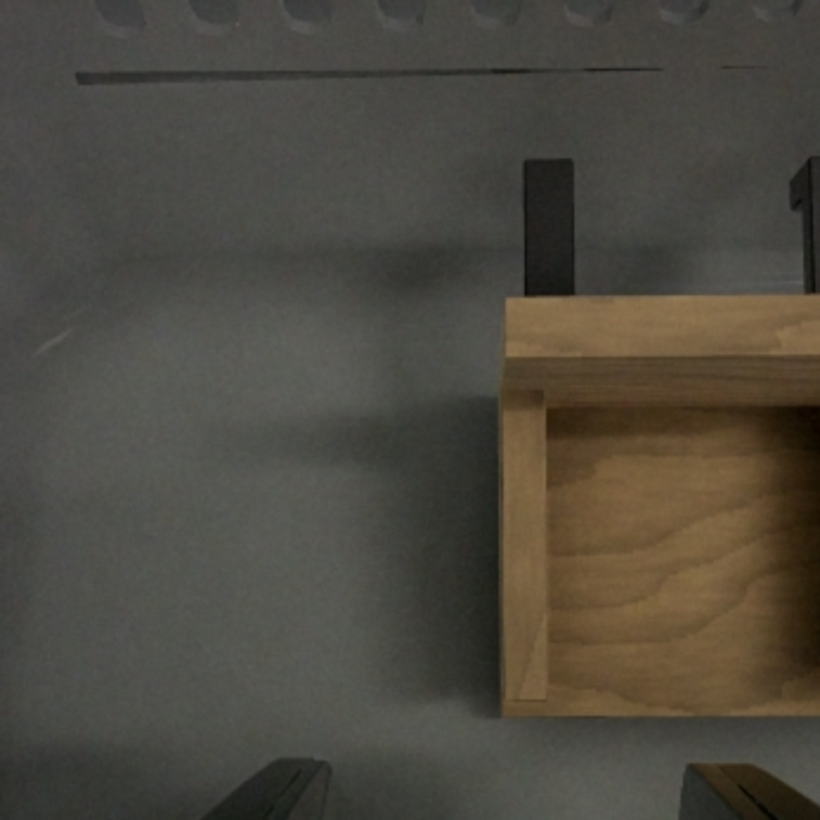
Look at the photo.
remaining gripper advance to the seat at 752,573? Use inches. ~1.7 in
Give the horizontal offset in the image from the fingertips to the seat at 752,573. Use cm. 3.3 cm right
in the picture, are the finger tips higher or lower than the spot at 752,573 lower
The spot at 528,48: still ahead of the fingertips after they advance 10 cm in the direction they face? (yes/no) no
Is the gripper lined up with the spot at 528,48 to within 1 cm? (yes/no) no
